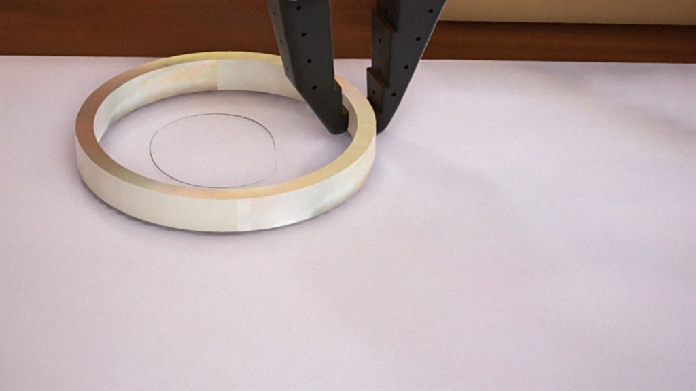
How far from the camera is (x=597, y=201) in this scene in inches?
26.12

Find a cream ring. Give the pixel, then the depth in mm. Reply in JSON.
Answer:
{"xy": [184, 208], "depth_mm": 641}

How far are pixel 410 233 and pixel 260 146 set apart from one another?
67 millimetres

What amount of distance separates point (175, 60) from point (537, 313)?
0.536 ft

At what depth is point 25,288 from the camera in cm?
62.2

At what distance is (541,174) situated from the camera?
67.6 centimetres

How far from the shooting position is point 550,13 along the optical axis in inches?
29.92

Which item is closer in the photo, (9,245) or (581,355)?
(581,355)

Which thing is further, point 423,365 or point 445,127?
point 445,127

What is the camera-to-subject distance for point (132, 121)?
701 millimetres

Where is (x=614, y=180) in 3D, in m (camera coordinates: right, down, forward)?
(0.081, -0.005, 0.674)

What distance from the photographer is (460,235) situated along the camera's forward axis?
25.45 inches

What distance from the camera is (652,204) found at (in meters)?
0.662

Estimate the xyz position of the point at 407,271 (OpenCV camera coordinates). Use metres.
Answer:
(0.017, 0.022, 0.631)

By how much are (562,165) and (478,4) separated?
0.098m

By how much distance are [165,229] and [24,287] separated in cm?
4.8

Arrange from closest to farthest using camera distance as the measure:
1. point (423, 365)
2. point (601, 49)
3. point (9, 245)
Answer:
point (423, 365) → point (9, 245) → point (601, 49)

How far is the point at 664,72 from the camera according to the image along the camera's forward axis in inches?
28.74
